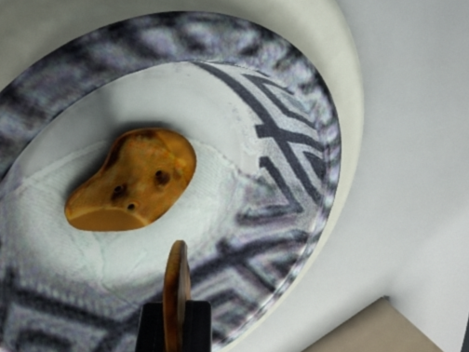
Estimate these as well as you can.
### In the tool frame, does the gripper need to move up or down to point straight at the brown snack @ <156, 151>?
Up

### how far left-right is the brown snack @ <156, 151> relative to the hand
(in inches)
Left 0.5 in

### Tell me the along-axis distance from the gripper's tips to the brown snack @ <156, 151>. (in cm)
Approx. 7.1 cm

